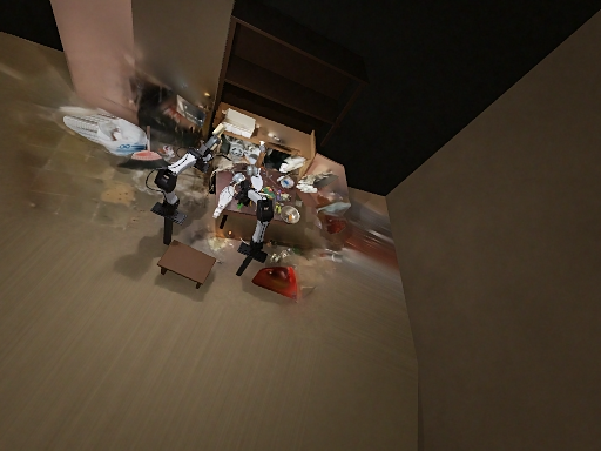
**is the spot at pixel (339, 89) nearer to camera compared to the spot at pixel (254, 242)**
No

**Taking depth into account, what's the distance between the spot at pixel (254, 242) and the spot at pixel (339, 89)? Use meters. No need to be exact. Just the number.**
1.4

**What depth would a depth sensor at the camera report for the spot at pixel (322, 67)? Use meters. No need to be exact. Just the number.**
2.0

